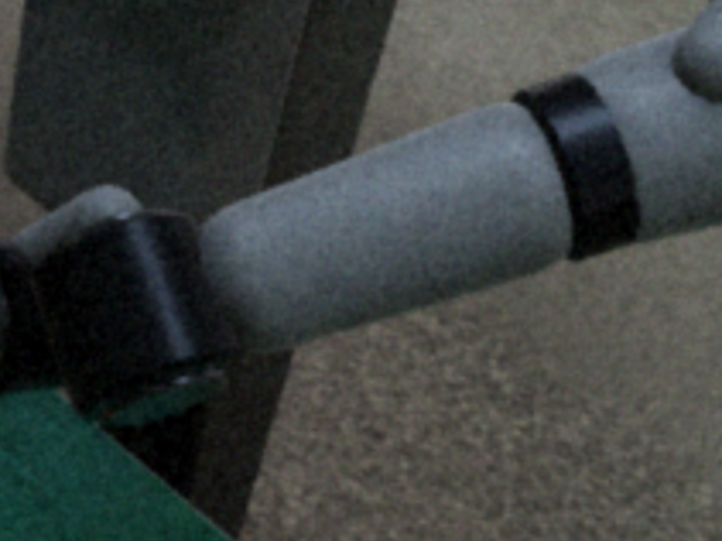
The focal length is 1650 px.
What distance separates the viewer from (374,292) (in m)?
0.560

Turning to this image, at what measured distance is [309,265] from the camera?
0.552 meters

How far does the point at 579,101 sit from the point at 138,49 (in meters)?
0.450

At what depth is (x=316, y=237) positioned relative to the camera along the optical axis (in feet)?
1.814

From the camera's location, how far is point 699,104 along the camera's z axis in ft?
1.852

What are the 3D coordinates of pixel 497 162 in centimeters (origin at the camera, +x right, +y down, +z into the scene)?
(4.5, -3.6, 56.0)

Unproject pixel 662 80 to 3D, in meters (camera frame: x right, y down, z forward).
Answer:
(0.100, -0.064, 0.568)

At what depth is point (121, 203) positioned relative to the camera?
1.866 ft

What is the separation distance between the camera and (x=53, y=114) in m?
1.039

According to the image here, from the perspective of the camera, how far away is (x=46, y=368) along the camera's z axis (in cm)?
58.6

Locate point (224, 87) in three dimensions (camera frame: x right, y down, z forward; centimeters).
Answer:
(-7.9, -10.6, 95.5)

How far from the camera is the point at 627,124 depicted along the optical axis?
56.4 cm

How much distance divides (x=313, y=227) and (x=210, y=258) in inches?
1.43

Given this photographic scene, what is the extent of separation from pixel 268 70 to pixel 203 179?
0.252ft

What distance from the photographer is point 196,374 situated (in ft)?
1.795
